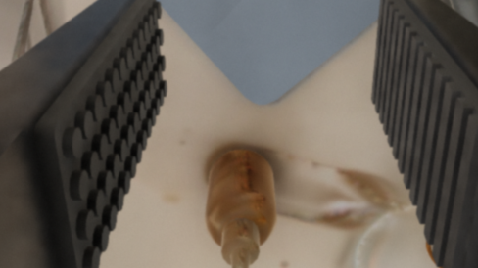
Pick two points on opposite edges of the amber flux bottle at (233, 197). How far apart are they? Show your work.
Actual size ≈ 2.3 cm
Opposite edges: (206, 197), (274, 197)
Size in the image = 274 - 206 = 68 px
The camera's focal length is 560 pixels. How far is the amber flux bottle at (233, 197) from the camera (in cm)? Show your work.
Depth = focal length * actual size / size in the image = 560 * 2.3 / 68 = 18.9 cm
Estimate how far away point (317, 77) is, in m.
0.200
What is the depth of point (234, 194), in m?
0.181
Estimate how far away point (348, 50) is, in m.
0.196
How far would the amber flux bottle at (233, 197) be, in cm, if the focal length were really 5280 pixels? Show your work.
Depth = focal length * actual size / size in the image = 5280 * 2.3 / 68 = 178.6 cm
